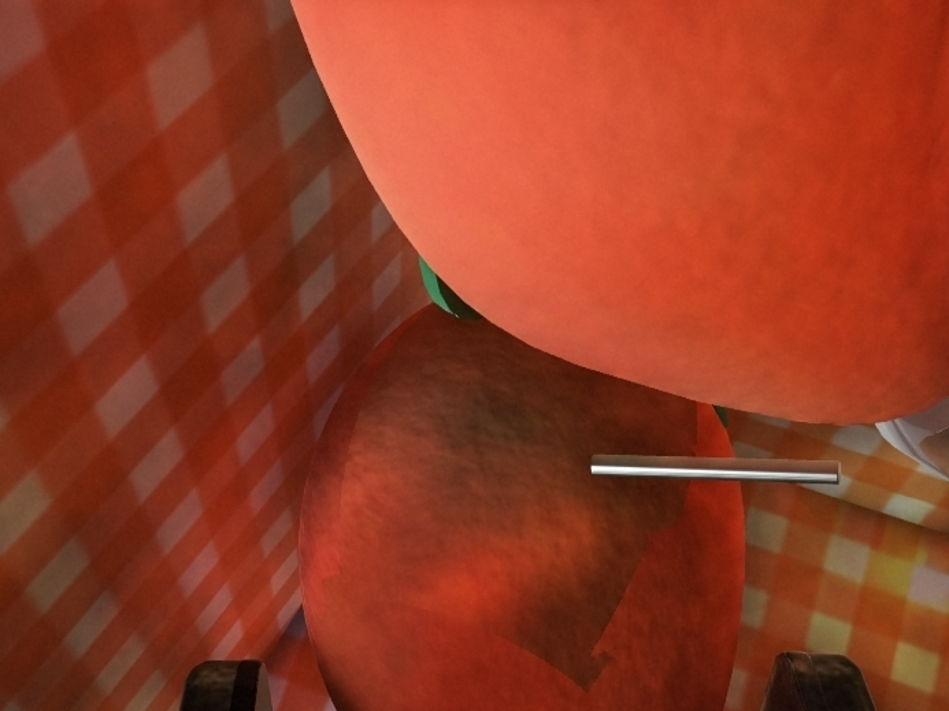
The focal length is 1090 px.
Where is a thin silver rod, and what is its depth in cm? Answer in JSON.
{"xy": [760, 474], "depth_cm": 7.6}
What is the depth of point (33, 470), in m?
0.072
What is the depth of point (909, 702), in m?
0.130
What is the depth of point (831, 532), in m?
0.138
